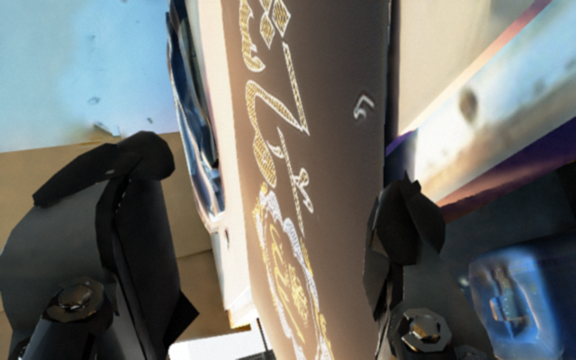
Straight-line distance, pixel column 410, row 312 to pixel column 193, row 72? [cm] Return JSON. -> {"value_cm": 60.1}
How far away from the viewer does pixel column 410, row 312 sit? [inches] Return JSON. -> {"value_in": 3.3}
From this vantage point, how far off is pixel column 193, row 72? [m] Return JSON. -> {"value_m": 0.640}
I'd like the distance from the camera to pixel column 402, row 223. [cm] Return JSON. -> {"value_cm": 11.2}
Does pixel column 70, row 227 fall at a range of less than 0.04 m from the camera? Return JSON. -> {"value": false}
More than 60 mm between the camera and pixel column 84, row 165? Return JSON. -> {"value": true}
